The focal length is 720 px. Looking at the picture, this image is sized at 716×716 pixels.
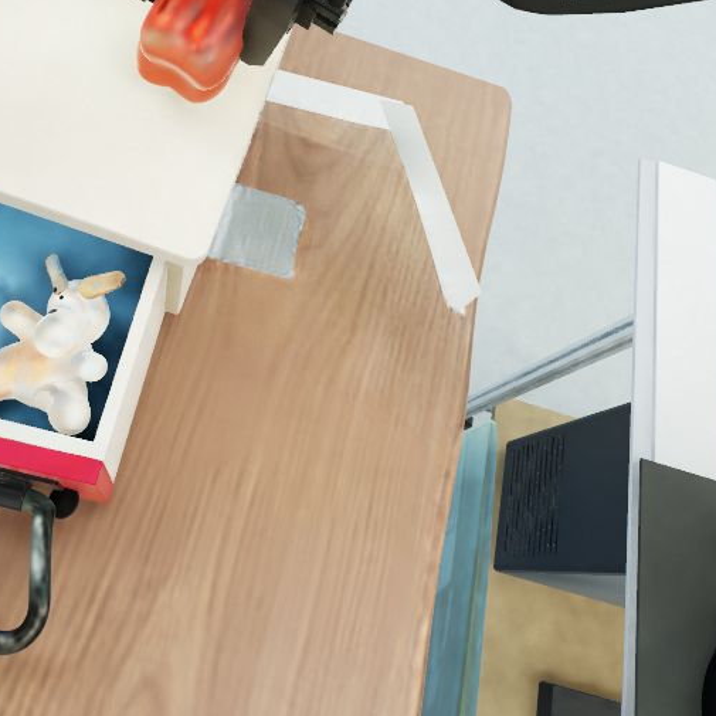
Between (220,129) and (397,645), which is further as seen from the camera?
(397,645)

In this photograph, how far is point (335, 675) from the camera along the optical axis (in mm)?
356

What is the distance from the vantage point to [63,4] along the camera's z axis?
0.944 ft

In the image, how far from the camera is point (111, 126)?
11.02 inches

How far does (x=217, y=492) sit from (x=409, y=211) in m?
0.193

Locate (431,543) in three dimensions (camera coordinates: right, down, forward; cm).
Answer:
(3.4, 8.7, 38.3)

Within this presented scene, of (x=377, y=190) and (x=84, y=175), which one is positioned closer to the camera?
(x=84, y=175)

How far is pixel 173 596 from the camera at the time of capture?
344 millimetres

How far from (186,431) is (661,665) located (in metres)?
0.253

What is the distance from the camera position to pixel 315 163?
418 mm

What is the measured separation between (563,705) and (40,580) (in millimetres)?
769

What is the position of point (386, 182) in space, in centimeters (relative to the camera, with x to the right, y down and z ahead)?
(1.6, -10.9, 42.8)

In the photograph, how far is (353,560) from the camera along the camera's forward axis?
370 millimetres

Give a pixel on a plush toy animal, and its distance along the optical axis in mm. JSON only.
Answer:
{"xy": [50, 384], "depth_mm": 280}

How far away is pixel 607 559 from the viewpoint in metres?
0.738

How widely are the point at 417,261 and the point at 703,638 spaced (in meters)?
0.232

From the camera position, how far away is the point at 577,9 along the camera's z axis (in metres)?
0.146
